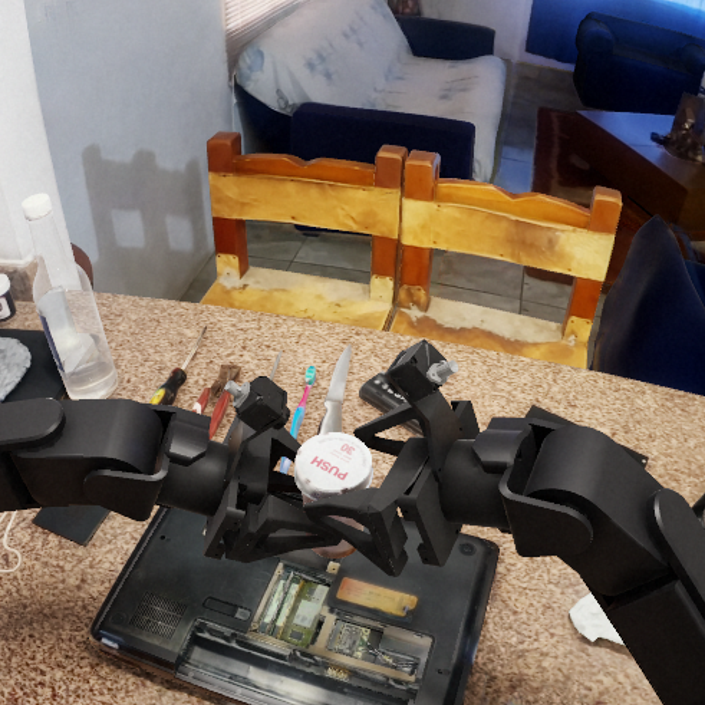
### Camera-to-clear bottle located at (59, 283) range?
That's 696 mm.

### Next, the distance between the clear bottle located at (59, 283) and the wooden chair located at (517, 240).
Straight line: 779 mm.

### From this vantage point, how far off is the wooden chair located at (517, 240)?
1161 mm, roughly.

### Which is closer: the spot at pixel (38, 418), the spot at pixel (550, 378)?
Closer: the spot at pixel (38, 418)

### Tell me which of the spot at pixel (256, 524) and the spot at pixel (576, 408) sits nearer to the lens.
The spot at pixel (256, 524) is nearer the lens.

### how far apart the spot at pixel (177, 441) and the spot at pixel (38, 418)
Roughly 105 mm in a straight line.

